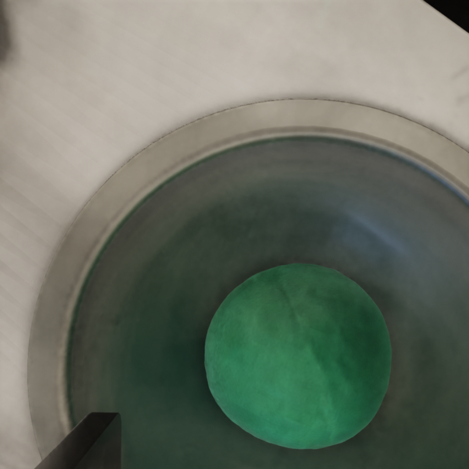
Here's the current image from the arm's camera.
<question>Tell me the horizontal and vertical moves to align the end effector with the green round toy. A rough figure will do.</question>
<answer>Left: 0 cm; up: 2 cm</answer>
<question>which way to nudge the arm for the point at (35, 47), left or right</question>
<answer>Left</answer>
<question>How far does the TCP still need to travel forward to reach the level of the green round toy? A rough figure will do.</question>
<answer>3 cm</answer>
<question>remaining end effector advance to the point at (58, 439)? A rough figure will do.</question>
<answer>3 cm</answer>
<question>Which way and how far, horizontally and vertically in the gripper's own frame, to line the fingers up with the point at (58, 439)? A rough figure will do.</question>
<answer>Left: 7 cm; down: 1 cm</answer>
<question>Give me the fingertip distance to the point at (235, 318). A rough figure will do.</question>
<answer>5 cm</answer>
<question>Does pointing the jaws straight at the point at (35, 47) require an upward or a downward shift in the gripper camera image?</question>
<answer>Up</answer>
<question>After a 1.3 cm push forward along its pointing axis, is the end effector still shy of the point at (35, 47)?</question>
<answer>Yes</answer>
